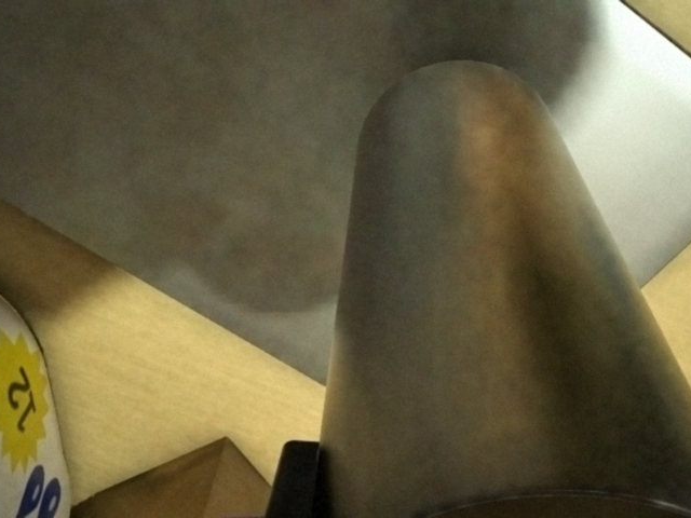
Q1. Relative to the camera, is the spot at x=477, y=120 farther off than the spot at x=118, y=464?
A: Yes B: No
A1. B

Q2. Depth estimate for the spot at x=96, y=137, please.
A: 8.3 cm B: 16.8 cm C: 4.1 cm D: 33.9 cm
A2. D

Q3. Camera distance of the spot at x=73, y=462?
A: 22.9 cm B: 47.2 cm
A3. B

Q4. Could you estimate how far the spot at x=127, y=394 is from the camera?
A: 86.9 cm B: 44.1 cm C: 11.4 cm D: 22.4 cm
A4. B

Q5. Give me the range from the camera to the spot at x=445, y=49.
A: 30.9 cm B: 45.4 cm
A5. A

